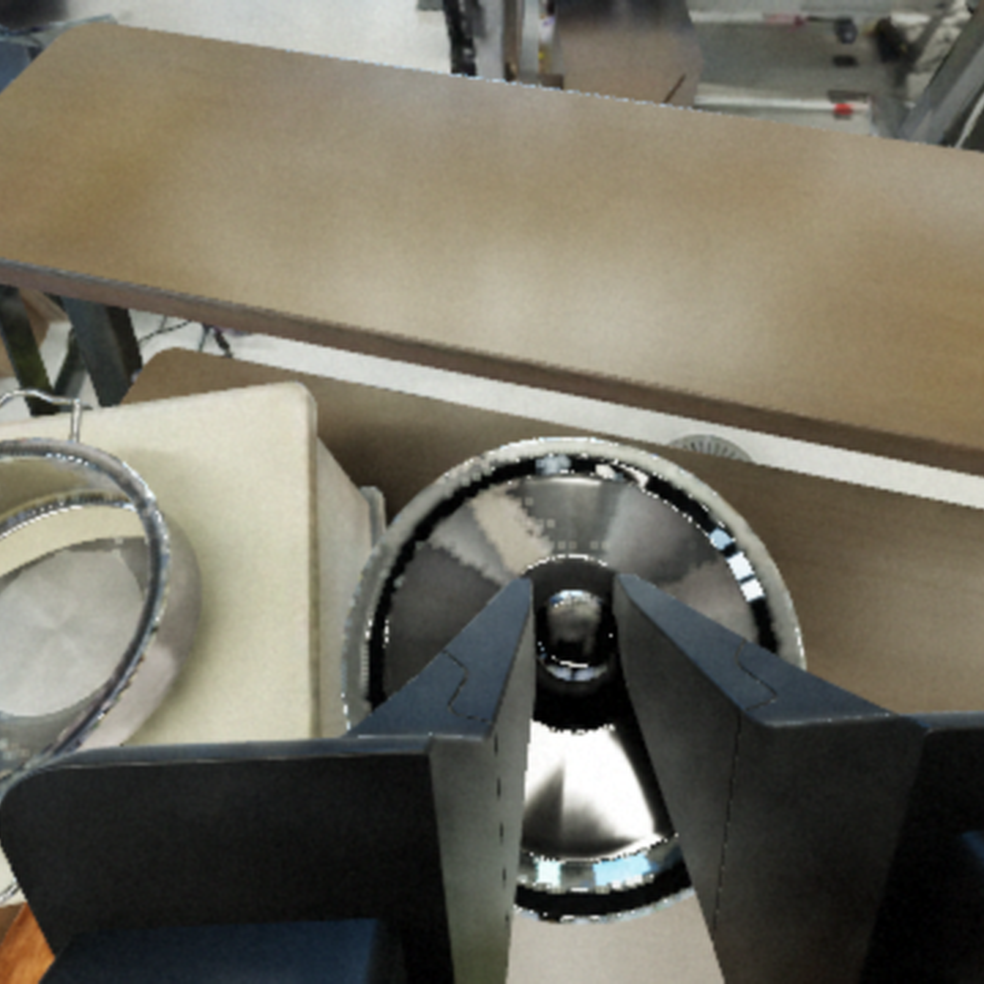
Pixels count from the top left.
The left/right displacement of the silver metal pot at (66, 673) relative to the tool tip is 14.3 cm to the left.
For the fingertips to be even with the silver metal pot at (66, 673), the arm must advance 3.6 cm.
In the gripper's frame, the silver metal pot at (66, 673) sits relative to its pointing line, up or down, at 4.4 cm down.
